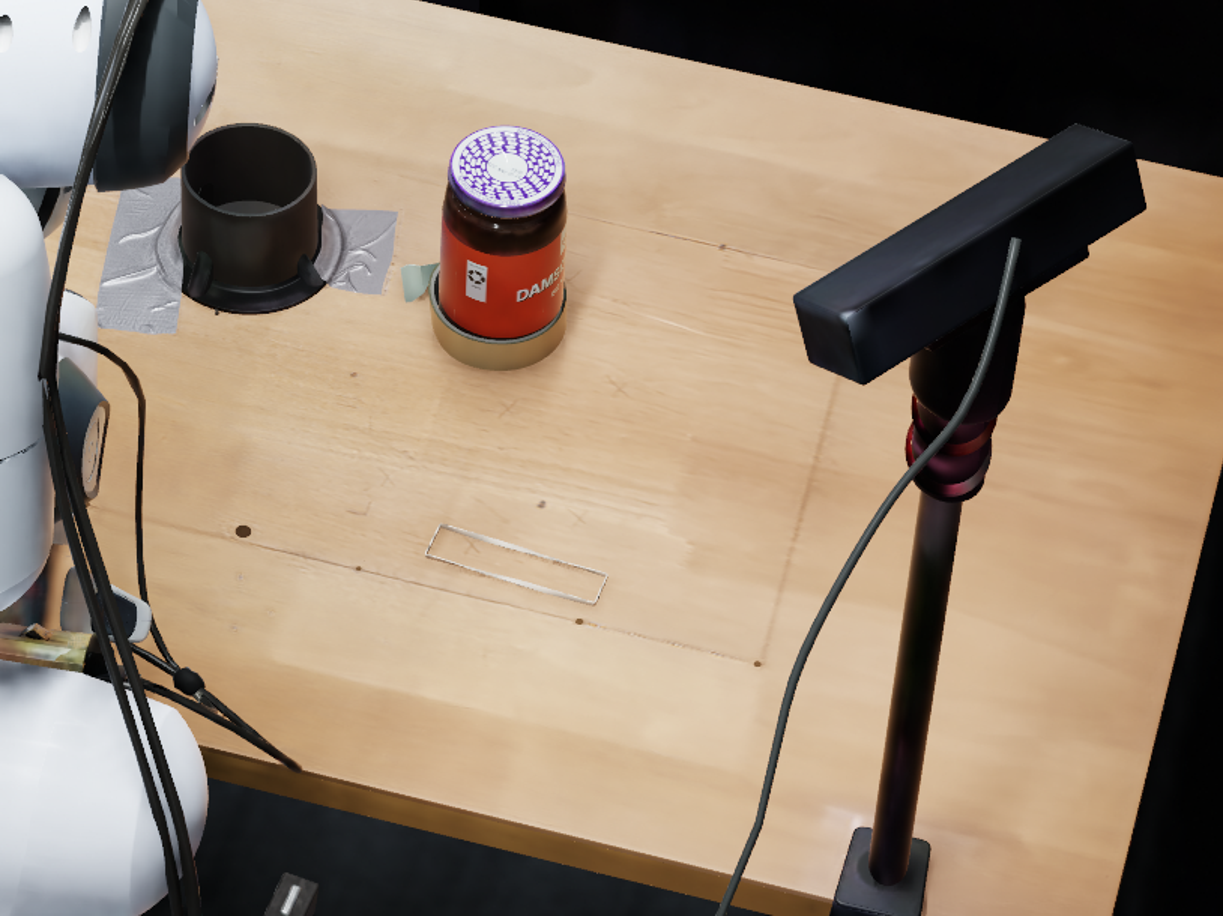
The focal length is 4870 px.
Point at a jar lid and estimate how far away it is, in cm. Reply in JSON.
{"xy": [493, 167], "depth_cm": 275.8}
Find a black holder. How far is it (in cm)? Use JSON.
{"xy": [233, 265], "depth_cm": 283.3}
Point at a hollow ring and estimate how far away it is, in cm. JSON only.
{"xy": [451, 338], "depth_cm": 281.9}
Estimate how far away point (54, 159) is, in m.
2.040
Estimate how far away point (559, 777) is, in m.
2.632
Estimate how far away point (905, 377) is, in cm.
284.8
